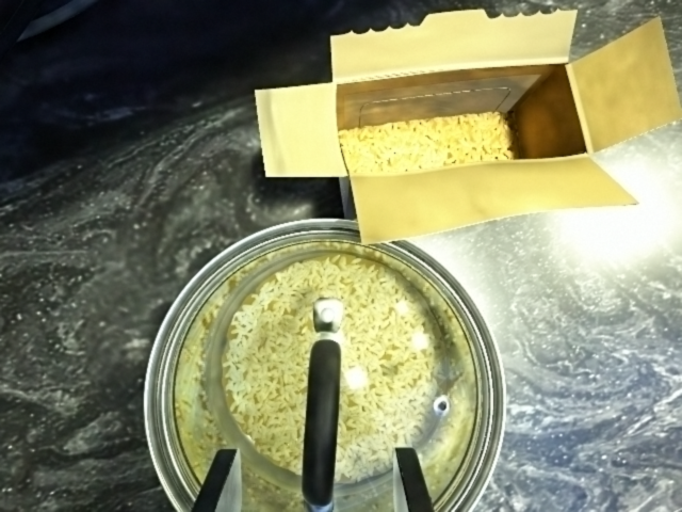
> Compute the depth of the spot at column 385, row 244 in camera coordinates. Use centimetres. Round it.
About 23 centimetres.
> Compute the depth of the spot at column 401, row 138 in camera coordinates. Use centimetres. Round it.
About 26 centimetres.
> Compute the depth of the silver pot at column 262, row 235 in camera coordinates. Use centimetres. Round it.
About 22 centimetres.
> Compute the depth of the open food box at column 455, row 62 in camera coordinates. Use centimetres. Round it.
About 20 centimetres.
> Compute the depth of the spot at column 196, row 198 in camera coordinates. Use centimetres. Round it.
About 32 centimetres.
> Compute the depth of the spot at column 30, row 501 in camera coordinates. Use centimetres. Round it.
About 31 centimetres.
